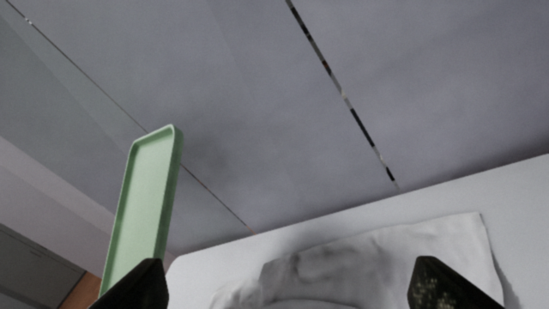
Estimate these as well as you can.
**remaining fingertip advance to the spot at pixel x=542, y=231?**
About 20.9 cm.

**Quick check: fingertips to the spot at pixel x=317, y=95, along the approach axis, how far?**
About 37.0 cm.

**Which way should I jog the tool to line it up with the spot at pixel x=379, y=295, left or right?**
Right.

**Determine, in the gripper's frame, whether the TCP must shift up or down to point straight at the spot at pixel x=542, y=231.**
Down.

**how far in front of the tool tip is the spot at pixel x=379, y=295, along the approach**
About 21.8 cm.

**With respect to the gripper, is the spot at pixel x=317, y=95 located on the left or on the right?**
Right.

